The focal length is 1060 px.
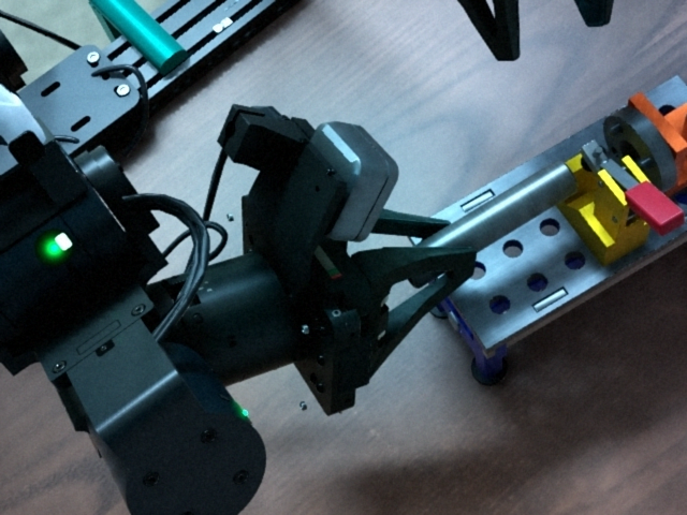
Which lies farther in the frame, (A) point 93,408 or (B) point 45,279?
(B) point 45,279

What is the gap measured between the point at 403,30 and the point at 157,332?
0.42m

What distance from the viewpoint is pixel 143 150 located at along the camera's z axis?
2.475 feet

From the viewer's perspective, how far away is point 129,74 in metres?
0.77

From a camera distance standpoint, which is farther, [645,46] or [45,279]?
[645,46]

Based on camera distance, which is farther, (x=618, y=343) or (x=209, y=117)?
(x=209, y=117)

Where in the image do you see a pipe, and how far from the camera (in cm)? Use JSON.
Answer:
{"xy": [553, 177], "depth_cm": 54.4}

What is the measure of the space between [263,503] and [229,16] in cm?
35.1

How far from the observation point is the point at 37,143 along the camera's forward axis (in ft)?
1.32

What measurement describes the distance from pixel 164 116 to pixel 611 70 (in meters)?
0.32

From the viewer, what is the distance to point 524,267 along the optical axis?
580 millimetres

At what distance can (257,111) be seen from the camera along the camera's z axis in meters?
0.47

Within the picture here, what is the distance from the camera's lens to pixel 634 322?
25.59 inches

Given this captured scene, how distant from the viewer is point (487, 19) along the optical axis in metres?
0.57

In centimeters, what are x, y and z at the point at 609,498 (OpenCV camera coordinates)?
(15.2, 13.8, 60.8)

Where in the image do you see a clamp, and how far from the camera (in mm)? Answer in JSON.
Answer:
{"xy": [629, 210], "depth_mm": 529}

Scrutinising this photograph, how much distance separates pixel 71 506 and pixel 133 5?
1.172 feet

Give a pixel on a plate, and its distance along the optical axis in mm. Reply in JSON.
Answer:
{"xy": [529, 265], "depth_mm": 580}

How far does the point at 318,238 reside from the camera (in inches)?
17.76

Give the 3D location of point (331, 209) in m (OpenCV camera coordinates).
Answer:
(-0.005, -0.020, 0.444)
